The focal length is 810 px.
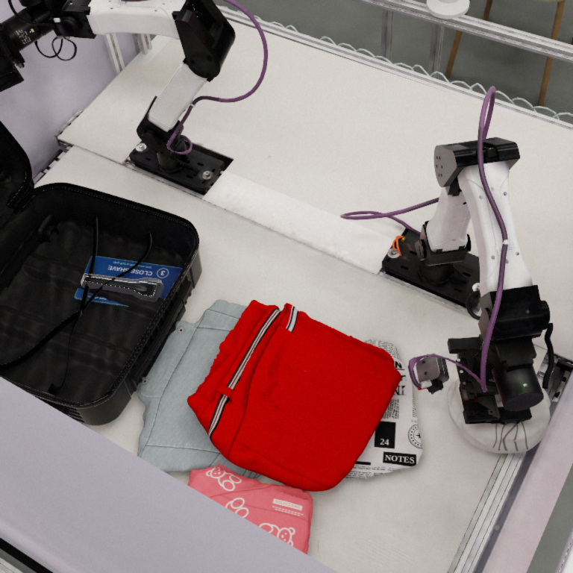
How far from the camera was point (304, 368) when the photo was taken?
4.563 feet

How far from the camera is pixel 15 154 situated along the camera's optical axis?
1559 millimetres

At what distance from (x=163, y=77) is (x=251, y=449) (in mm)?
1011

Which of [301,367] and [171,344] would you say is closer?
[301,367]

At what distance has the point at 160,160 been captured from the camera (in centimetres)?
170.8

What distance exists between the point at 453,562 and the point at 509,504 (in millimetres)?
143

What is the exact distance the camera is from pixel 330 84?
1884mm

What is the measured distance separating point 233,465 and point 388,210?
63.1 cm

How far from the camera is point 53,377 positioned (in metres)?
1.465

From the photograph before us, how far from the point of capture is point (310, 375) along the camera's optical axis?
1.384 metres

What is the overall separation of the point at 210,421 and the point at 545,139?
96.9cm

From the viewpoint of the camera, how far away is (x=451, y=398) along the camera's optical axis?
134.6 cm

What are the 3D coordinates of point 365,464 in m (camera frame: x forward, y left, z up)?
(1.339, -0.131, -0.295)

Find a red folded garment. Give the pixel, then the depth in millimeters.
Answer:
[275, 374], 1379 millimeters

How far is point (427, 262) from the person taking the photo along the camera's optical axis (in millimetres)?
1433

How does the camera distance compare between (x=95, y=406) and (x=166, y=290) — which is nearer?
(x=95, y=406)

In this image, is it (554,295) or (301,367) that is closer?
(301,367)

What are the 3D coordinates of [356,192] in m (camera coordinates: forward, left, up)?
(1.691, -0.146, 0.196)
